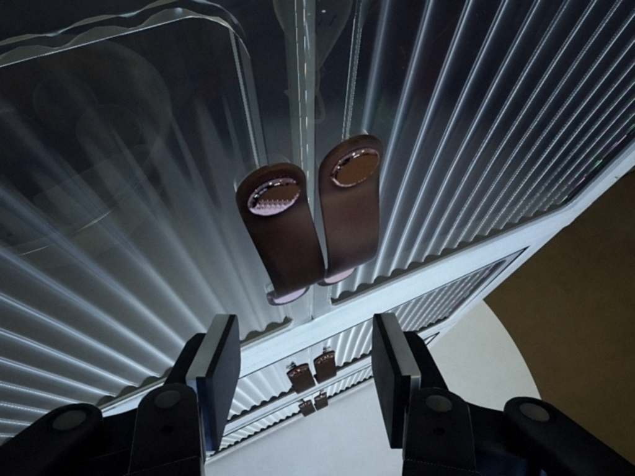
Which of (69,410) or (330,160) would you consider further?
(330,160)

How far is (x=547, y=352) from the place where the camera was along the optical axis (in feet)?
5.00

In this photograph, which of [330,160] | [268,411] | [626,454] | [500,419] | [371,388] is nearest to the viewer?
[500,419]

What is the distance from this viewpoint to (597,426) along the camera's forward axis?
1.41 meters

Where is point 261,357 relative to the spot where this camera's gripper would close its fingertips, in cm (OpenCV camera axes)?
(-3.2, 4.4, 12.3)

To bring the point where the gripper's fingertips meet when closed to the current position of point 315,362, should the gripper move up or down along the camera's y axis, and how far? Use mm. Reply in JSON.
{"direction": "down", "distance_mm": 77}

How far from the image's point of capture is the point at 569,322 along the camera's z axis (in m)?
1.58

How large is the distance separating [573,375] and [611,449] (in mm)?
1728

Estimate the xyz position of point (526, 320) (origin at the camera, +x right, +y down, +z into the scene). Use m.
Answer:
(0.812, 0.322, 1.580)

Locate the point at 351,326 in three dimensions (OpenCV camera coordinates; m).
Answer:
(0.025, 0.065, 0.299)

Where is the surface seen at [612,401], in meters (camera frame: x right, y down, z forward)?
(1.048, 0.583, 1.442)

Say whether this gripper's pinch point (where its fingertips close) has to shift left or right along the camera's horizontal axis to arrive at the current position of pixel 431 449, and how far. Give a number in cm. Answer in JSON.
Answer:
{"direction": "right", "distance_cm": 2.4}

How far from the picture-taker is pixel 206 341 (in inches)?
4.31

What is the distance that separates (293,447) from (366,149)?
73.2 centimetres

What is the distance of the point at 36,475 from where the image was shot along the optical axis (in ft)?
0.22

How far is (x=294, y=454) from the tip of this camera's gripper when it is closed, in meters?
0.68

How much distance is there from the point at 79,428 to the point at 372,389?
0.75 metres

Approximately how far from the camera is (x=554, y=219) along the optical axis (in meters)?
0.29

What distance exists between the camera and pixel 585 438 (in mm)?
75

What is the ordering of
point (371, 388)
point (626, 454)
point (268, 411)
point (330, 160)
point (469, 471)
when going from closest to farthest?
point (469, 471) < point (330, 160) < point (268, 411) < point (371, 388) < point (626, 454)

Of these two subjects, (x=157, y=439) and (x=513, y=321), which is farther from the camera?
(x=513, y=321)

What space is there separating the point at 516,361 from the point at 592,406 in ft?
3.06

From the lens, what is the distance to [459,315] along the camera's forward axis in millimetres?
521

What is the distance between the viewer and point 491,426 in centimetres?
8.5

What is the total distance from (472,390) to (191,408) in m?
0.80

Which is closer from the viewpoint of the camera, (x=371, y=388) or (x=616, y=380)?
(x=371, y=388)

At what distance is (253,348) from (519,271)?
1693 mm
